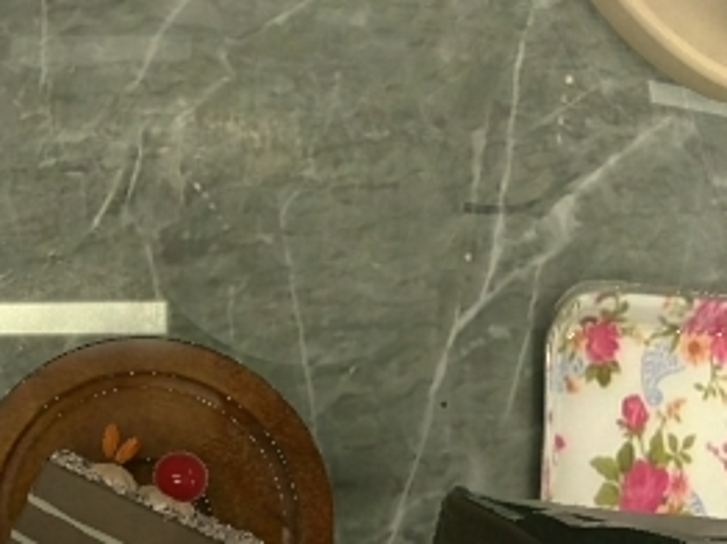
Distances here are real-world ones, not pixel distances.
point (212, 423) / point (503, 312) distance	12.0 centimeters
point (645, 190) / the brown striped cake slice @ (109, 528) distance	24.7 centimeters
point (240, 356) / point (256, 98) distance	9.5 centimeters
